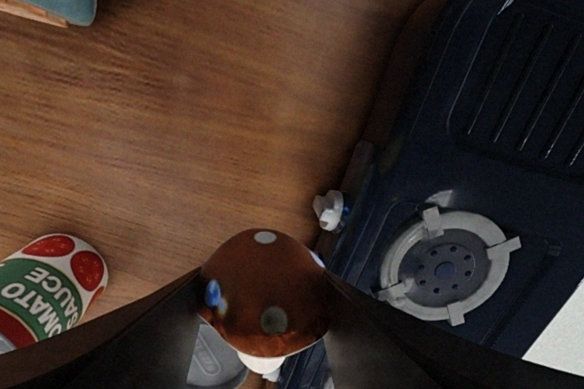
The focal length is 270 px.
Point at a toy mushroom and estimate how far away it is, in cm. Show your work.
Location: (254, 284)
Edge pixels: (220, 246), (313, 344)
Span in the image = sqrt((313 - 220)^2 + (344 - 246)^2) = 135 px
Actual span: about 4.3 cm
Depth = focal length * actual span / span in the image = 270 * 4.3 / 135 = 8.6 cm
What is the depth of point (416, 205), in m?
0.162
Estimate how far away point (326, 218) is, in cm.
17.0
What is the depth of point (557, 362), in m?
1.167
